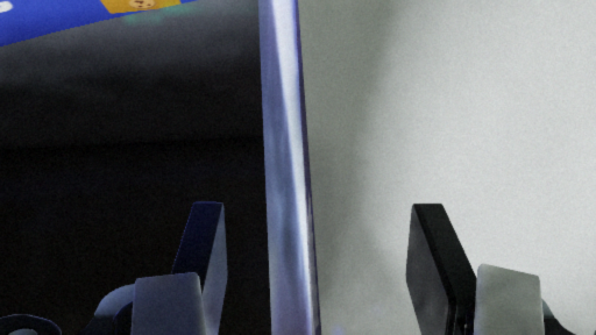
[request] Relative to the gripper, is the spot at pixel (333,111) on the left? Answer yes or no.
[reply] No
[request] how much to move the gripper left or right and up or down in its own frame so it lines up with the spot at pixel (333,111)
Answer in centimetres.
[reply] right by 1.8, then down by 5.4
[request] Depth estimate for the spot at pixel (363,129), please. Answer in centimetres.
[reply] 38.6
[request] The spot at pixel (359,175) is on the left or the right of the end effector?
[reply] right
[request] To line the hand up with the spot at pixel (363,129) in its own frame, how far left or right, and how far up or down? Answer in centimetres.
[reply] right by 3.7, then down by 6.3
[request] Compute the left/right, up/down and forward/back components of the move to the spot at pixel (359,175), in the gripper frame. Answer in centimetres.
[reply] right by 3.3, then down by 8.7, then forward by 21.7
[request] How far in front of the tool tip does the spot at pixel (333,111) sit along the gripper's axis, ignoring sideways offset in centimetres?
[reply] 24.3
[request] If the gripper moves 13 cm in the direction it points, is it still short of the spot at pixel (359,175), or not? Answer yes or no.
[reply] Yes
